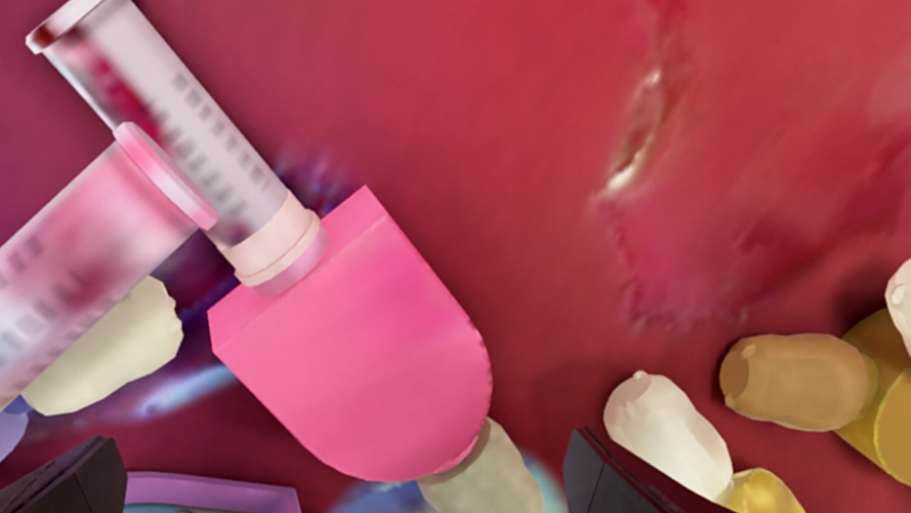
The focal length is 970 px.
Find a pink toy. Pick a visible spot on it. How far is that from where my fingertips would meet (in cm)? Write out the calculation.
Where the fingertips would meet: at (341, 422), depth ~ 14.4 cm
Pink toy: at (323, 311), depth ~ 21.6 cm
Forward = object depth - fingertip depth = 21.6 - 14.4 = 7.2 cm
Right of the fingertips ~ -0.7 cm
Down from the fingertips ~ -1.7 cm
Distance = sqrt(forward**2 + right**2 + down**2) = sqrt(7.2**2 + (-0.7)**2 + (-1.7)**2) = 7.4 cm
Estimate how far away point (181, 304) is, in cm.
23.6
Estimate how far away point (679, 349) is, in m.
0.274
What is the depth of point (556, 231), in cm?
25.1
